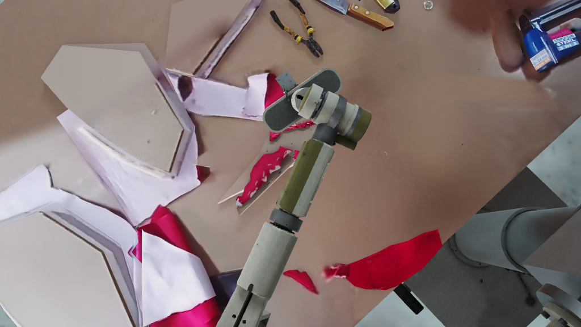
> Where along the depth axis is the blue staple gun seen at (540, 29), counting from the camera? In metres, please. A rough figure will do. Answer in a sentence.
The blue staple gun seen at (540, 29) has a depth from the camera of 1.2m.
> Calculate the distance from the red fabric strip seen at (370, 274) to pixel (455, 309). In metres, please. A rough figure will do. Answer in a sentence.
From the red fabric strip seen at (370, 274) to pixel (455, 309) it is 0.7m.
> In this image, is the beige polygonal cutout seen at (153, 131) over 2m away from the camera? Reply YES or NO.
NO
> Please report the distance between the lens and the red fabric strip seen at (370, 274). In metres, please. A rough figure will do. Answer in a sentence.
In camera coordinates, the red fabric strip seen at (370, 274) has a depth of 1.2m.
